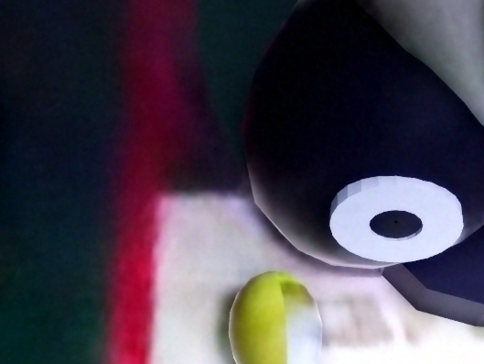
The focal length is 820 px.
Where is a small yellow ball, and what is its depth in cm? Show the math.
Position in the image: (288, 353)
Edge pixels: (228, 328), (321, 328)
Span in the image = 321 - 228 = 93 px
Real span ~ 1.9 cm
Distance from the camera = focal length * real span / span in the image = 820 * 1.9 / 93 = 16.8 cm
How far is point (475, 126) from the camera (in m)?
0.14
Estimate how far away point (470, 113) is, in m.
0.14
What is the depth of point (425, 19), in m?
0.13
